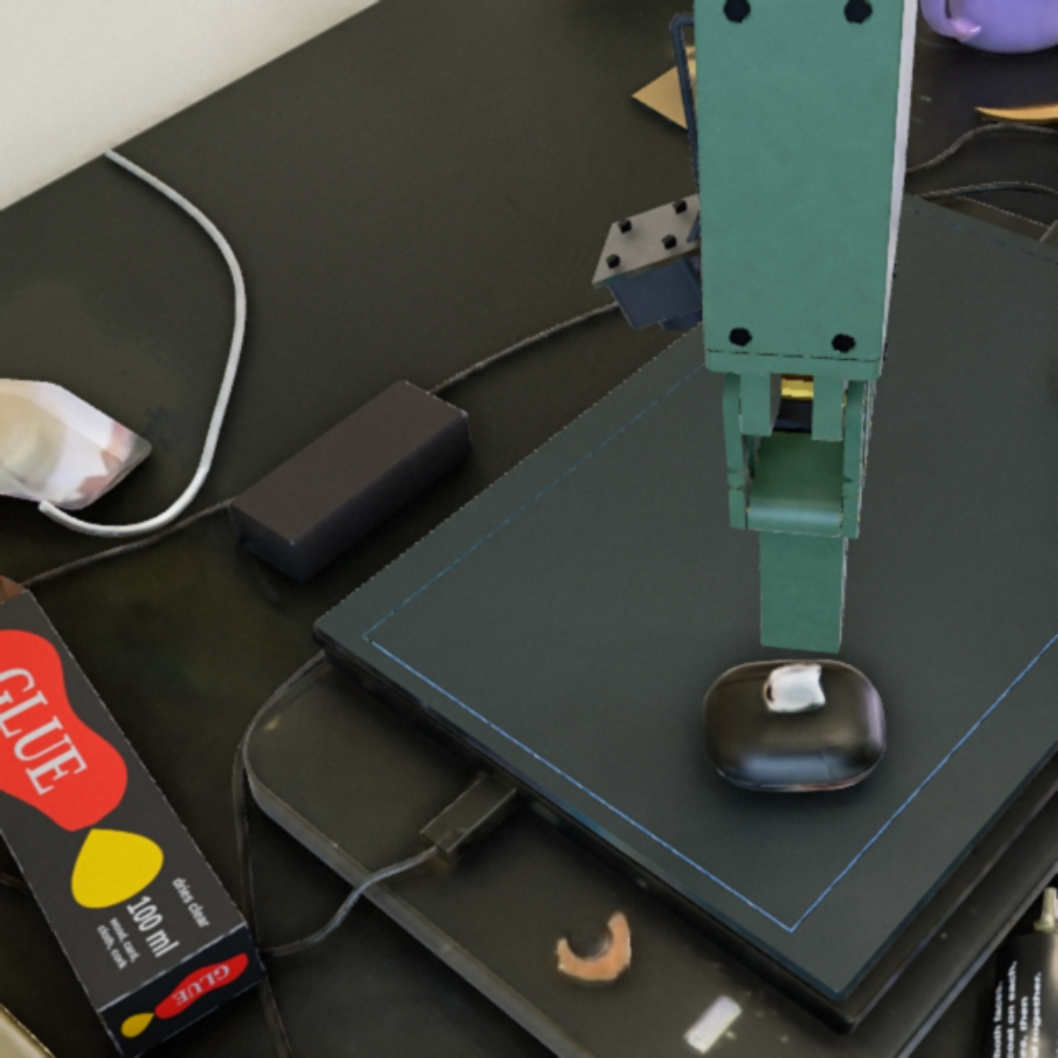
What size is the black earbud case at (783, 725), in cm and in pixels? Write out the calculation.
Actual span ≈ 5.8 cm
Opposite edges: (702, 725), (885, 725)
Span in pixels = 885 − 702 = 183 px
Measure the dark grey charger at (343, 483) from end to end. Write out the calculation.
Actual span ≈ 11.0 cm
Opposite edges: (253, 552), (449, 405)
Span in pixels = √((449 − 253)² + (552 − 405)²) = 245 px
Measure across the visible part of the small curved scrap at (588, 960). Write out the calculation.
Actual span ≈ 2.4 cm
Opposite edges: (560, 973), (629, 942)
Span in pixels = √((629 − 560)² + (973 − 942)²) = 76 px
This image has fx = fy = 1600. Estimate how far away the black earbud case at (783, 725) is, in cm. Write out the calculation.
Depth = focal length × actual span ÷ span in pixels = 1600 × 5.8 ÷ 183 = 50.7 cm
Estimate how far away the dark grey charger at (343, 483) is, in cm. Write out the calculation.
Depth = focal length × actual span ÷ span in pixels = 1600 × 11.0 ÷ 245 = 71.8 cm
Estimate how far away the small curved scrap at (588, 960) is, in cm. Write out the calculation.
Depth = focal length × actual span ÷ span in pixels = 1600 × 2.4 ÷ 76 = 50.5 cm
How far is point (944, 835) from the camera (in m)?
0.500
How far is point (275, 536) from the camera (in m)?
0.666
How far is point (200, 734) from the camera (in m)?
0.622
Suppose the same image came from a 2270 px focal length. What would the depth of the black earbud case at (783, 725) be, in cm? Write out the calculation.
Depth = focal length × actual span ÷ span in pixels = 2270 × 5.8 ÷ 183 = 71.9 cm
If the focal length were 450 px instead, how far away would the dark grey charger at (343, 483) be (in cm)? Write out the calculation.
Depth = focal length × actual span ÷ span in pixels = 450 × 11.0 ÷ 245 = 20.2 cm
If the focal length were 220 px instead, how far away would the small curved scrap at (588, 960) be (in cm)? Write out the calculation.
Depth = focal length × actual span ÷ span in pixels = 220 × 2.4 ÷ 76 = 6.9 cm
